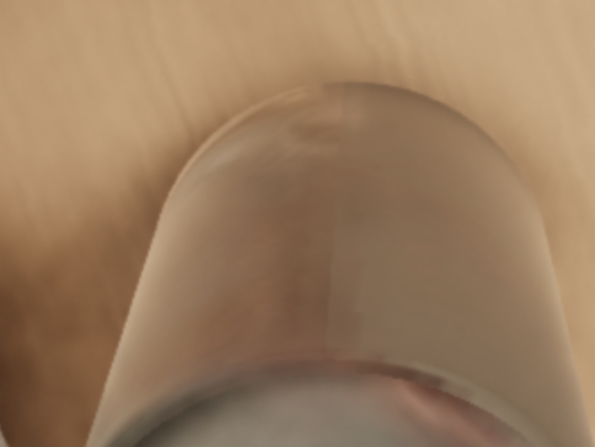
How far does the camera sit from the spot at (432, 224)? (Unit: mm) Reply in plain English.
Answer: The spot at (432, 224) lies at roughly 214 millimetres from the camera.
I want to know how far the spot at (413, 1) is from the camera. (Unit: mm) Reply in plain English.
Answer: The distance from the camera to the spot at (413, 1) is 270 millimetres.
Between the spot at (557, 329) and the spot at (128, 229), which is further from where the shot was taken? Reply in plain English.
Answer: Of the two, the spot at (128, 229) and the spot at (557, 329), the farther is the spot at (128, 229).
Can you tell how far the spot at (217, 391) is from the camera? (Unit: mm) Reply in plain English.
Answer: The distance between the lens and the spot at (217, 391) is 172 millimetres.
